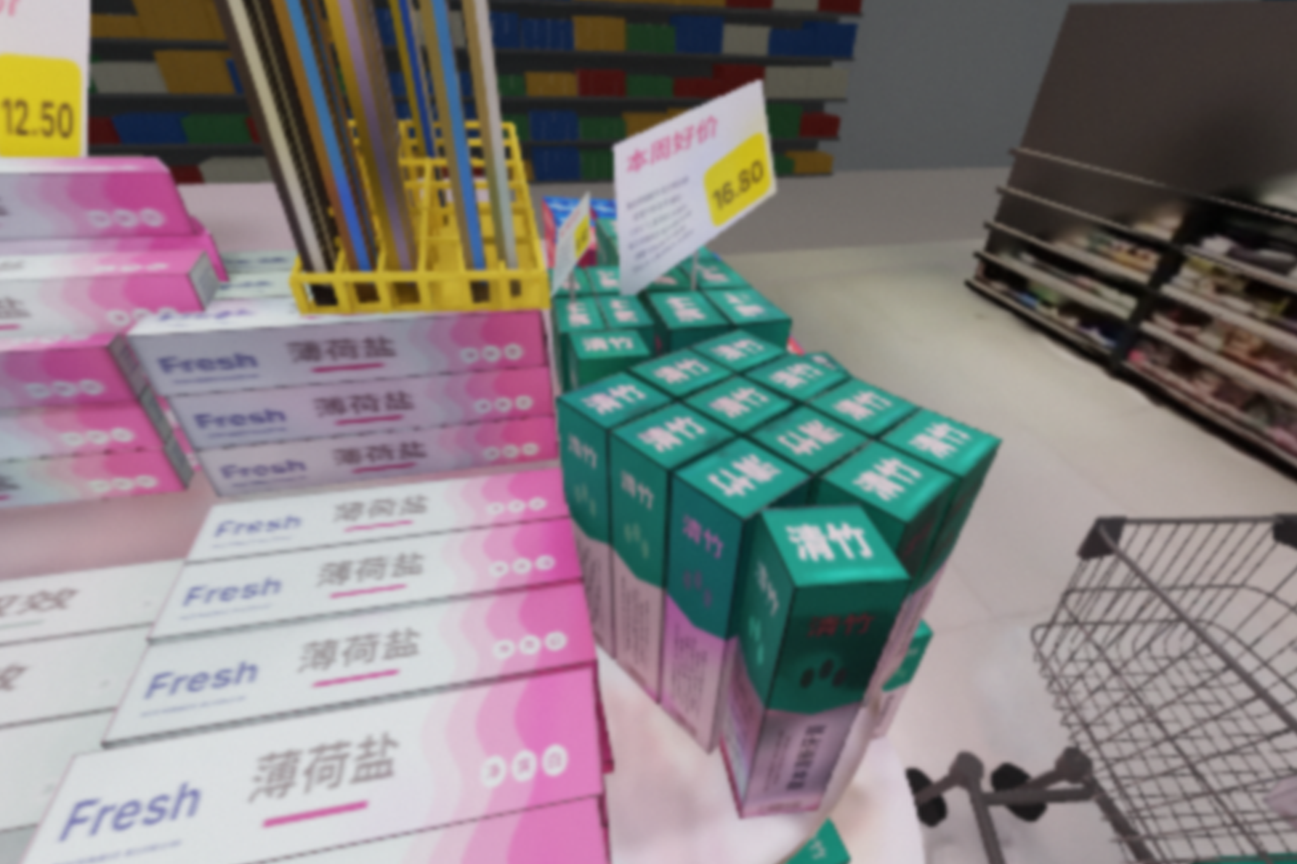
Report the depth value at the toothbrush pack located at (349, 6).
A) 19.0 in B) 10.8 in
B
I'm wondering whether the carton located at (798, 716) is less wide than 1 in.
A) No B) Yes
A
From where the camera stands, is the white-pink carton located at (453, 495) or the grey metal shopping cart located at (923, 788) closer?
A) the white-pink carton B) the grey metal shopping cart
A
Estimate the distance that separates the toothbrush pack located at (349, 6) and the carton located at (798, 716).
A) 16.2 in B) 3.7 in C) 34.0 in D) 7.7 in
A
